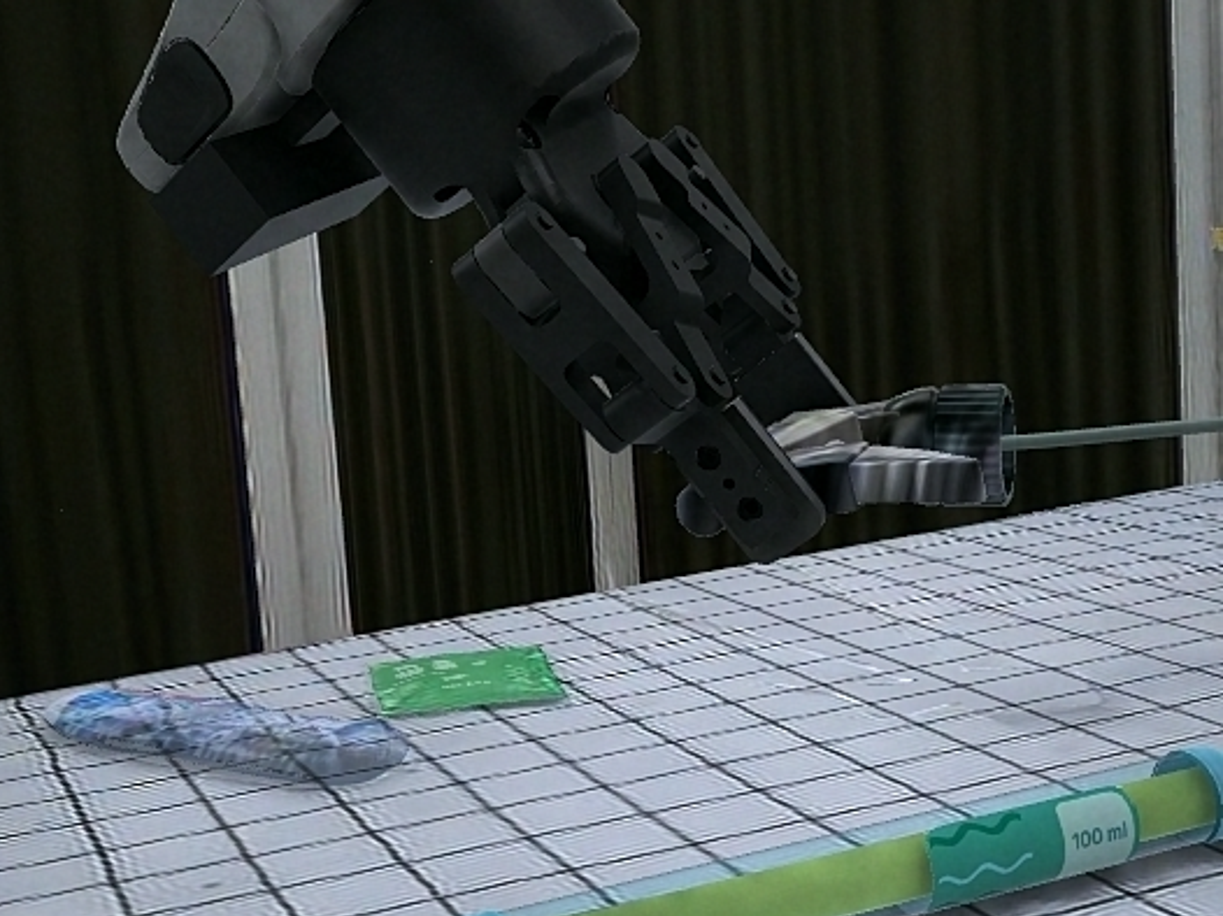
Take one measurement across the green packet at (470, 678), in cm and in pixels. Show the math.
Physical size ≈ 8.8 cm
Edge pixels: (372, 690), (552, 669)
Size in the image = √((552 - 372)² + (690 - 669)²) = 181 px
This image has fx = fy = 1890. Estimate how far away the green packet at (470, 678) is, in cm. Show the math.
Depth = focal length · physical size / size in the image = 1890 · 8.8 / 181 = 91.9 cm
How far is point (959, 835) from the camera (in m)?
0.585
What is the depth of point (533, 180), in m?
0.454
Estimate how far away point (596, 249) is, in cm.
46.0
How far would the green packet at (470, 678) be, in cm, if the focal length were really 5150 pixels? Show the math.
Depth = focal length · physical size / size in the image = 5150 · 8.8 / 181 = 250.4 cm
